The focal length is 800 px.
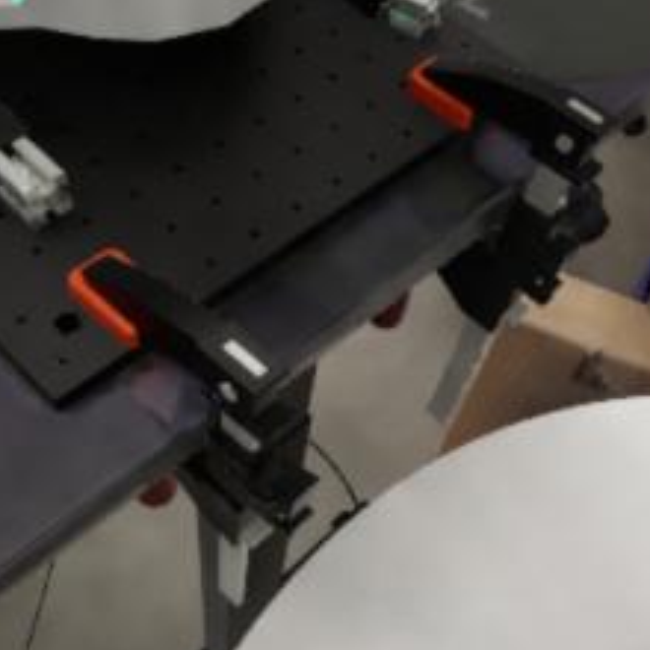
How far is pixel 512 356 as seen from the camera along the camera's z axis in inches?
42.66

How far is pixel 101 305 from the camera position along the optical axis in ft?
1.044

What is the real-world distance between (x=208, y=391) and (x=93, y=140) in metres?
0.153

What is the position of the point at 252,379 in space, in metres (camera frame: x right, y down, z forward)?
(-0.025, 0.020, 0.275)

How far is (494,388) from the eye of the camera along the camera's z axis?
113.8 cm

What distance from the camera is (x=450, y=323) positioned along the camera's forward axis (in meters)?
1.636

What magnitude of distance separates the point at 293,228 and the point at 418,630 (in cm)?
29.1

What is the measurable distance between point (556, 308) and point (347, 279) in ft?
2.473

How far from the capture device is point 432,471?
1.911 feet

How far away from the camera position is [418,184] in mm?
410

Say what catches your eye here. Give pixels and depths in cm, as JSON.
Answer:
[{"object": "clamp", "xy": [234, 364], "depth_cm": 27.8}]

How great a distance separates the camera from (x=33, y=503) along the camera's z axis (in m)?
0.285

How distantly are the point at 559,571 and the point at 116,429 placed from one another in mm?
367

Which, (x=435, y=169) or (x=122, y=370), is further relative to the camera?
(x=435, y=169)

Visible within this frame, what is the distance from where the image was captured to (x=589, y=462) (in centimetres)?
60.3

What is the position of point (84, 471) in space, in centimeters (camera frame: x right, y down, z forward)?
(-9.0, 5.6, 29.5)
